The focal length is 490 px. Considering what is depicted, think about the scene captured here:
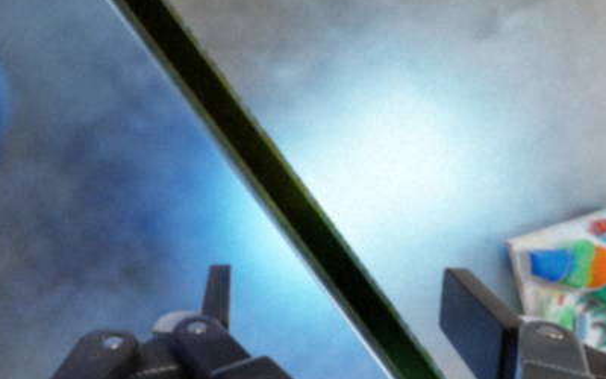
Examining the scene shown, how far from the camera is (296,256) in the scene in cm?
20.3

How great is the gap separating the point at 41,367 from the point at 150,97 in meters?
0.120

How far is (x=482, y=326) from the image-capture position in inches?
5.57

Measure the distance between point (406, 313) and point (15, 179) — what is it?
16.8 cm

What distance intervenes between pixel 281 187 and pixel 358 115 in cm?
8.8

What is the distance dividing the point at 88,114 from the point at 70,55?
0.024m

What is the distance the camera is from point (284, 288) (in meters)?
0.205

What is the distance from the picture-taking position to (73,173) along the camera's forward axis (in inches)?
7.25

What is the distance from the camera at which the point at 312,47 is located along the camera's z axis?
0.193 m

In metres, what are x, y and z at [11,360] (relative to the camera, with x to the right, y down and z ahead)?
(-0.120, 0.070, 0.191)

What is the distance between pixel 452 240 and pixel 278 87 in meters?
0.094

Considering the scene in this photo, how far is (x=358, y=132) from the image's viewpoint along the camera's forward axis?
0.657 ft

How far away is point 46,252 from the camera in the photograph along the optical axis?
0.187 meters

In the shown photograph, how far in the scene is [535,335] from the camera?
4.80 inches

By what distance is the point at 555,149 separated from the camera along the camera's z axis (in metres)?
0.214

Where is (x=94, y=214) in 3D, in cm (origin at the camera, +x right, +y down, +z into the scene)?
(-8.4, 1.0, 18.8)

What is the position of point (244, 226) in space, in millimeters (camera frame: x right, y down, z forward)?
(-25, 15, 198)
